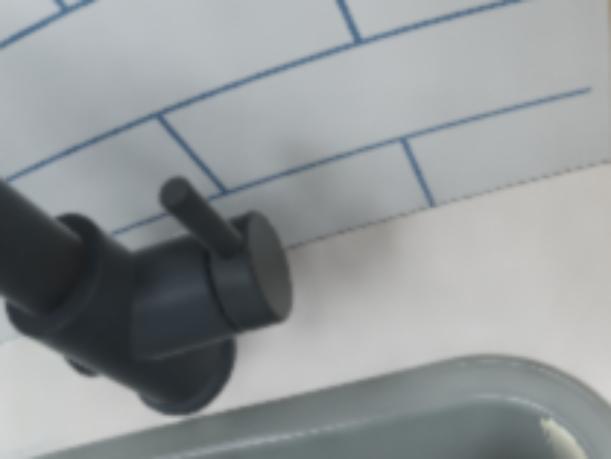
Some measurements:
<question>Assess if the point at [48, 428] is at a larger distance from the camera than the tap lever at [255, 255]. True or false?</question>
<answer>True.</answer>
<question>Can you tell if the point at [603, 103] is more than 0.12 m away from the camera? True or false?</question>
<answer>True.</answer>
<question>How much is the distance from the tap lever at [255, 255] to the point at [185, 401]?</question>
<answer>0.063 m.</answer>
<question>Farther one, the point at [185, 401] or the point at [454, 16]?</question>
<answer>The point at [185, 401].</answer>
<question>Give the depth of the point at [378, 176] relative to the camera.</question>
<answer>0.204 m.</answer>
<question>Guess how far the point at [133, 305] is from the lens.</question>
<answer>0.179 m.</answer>
